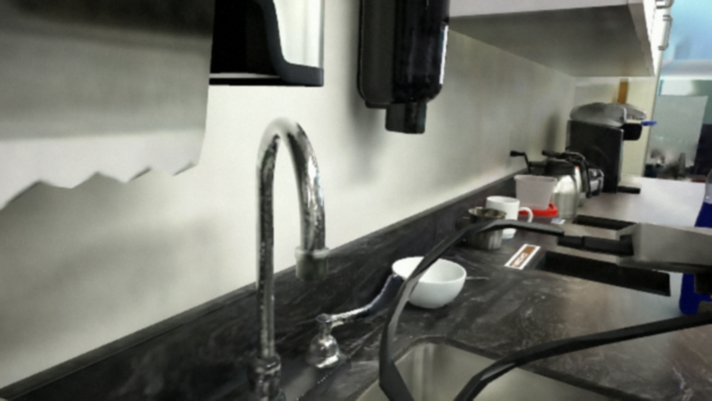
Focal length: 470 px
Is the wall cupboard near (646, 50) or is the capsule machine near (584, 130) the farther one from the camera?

capsule machine

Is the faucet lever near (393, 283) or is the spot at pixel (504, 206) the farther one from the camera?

spot at pixel (504, 206)

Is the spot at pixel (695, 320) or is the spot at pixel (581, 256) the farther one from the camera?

spot at pixel (581, 256)

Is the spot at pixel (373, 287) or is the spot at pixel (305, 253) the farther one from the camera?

spot at pixel (373, 287)

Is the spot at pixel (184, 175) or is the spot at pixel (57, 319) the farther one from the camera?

spot at pixel (184, 175)

